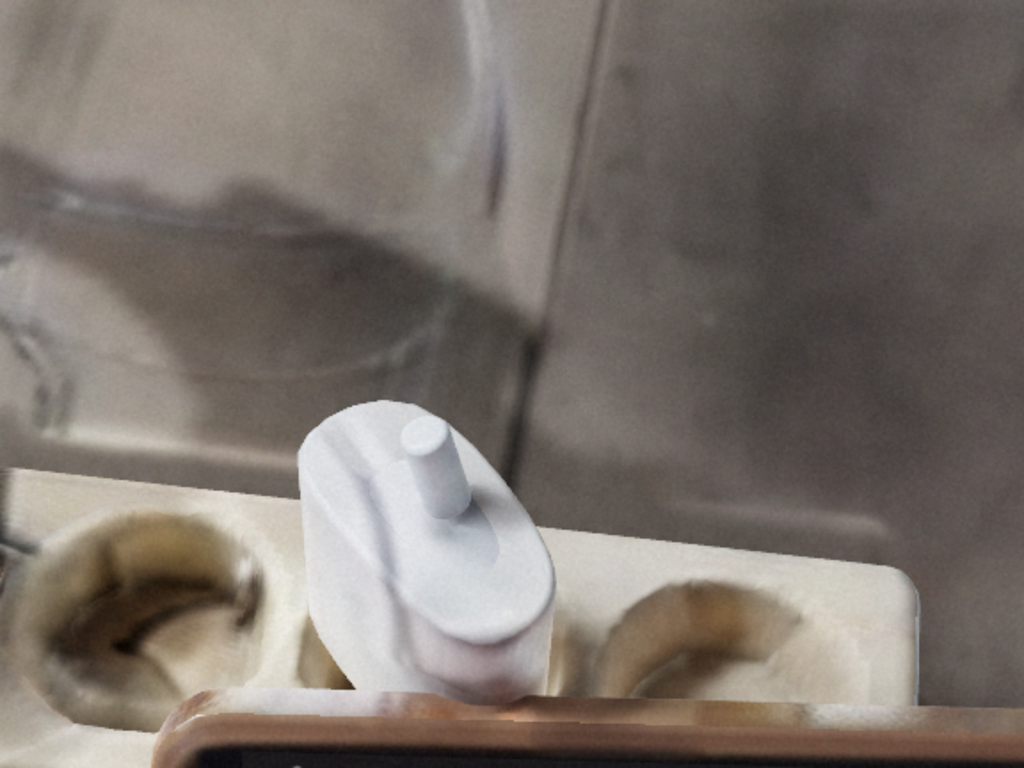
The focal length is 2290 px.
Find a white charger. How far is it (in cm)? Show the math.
Pixel: (427, 532)
Endpoints: (418, 407), (440, 694)
Size in pixels = √((440 − 418)² + (694 − 407)²) = 288 px
Real size ≈ 4.2 cm
Depth = focal length × real size ÷ size in pixels = 2290 × 4.2 ÷ 288 = 33.4 cm
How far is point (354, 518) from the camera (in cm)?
32.3
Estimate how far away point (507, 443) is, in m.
0.441
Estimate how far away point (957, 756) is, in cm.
33.0
